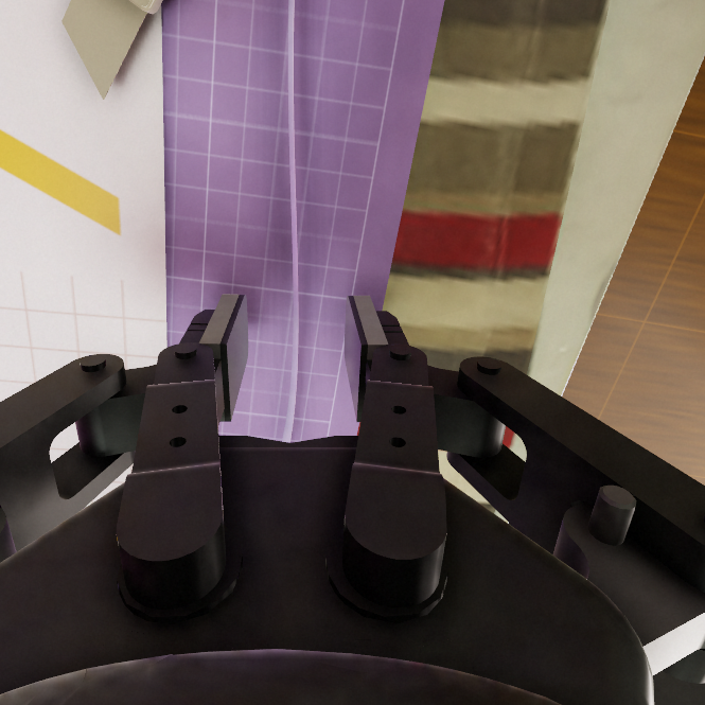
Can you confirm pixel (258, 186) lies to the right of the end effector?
no
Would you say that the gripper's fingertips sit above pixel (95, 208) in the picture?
No.
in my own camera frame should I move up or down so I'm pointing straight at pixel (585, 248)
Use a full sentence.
In the gripper's camera frame, the direction toward pixel (585, 248) is up.
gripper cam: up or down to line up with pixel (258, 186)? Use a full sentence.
The gripper, to aim squarely at pixel (258, 186), must move in the image up.
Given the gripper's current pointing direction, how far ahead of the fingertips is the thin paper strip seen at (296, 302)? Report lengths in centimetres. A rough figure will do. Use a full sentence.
Ignoring sideways offset, the thin paper strip seen at (296, 302) is ahead of the fingertips along the gripper's axis by 1 centimeter.
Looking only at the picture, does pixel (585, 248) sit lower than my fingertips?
No.
